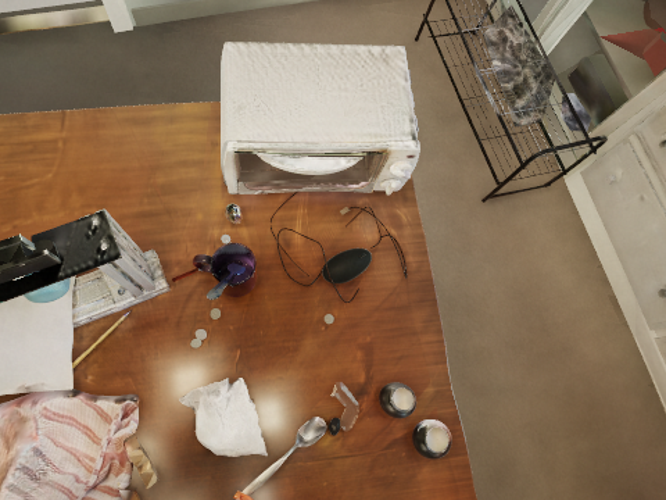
How far from the camera would you say the shoe rack at (x=530, y=100) is? Roughly 1771 mm from the viewpoint.
Along the viewing direction, how far away is the white toaster oven at (x=279, y=89)? 861 mm, roughly.
I'd like to know which is nearer the camera: the furniture at (x=641, y=253) or the white crumpled tissue at (x=217, y=407). The white crumpled tissue, I think.
camera-to-point at (x=632, y=440) minus camera-to-point at (x=386, y=390)? Around 893 mm deeper.
How far does the camera sit from the point at (x=364, y=385)? 915 mm or so.
